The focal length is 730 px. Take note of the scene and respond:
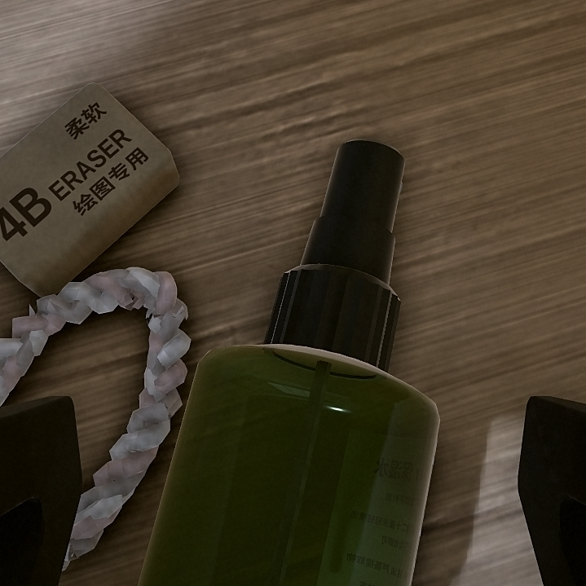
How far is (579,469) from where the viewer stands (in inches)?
3.04

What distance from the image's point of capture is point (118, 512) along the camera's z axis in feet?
0.442

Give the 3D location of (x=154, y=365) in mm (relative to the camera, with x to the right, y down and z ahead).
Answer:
(-27, 14, 141)

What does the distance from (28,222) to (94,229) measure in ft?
0.041

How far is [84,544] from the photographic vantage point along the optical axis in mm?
129

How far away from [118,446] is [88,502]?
11mm

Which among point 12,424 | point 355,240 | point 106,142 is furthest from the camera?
point 106,142

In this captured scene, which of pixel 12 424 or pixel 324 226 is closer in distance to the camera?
pixel 12 424

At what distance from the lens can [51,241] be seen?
0.140m

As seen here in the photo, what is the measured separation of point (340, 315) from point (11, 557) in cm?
6.0

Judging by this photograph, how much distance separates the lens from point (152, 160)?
14.4cm

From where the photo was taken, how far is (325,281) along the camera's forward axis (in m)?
0.120

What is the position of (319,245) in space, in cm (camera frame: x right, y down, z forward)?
(0.5, -0.8, 12.6)

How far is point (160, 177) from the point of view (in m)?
0.147

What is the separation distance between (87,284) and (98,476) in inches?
1.47

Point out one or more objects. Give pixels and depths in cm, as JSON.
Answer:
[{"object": "braided hair tie", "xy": [165, 322], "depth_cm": 14.2}, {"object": "eraser", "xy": [85, 200], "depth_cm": 14.2}]

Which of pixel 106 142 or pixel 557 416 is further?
pixel 106 142

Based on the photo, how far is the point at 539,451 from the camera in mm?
89
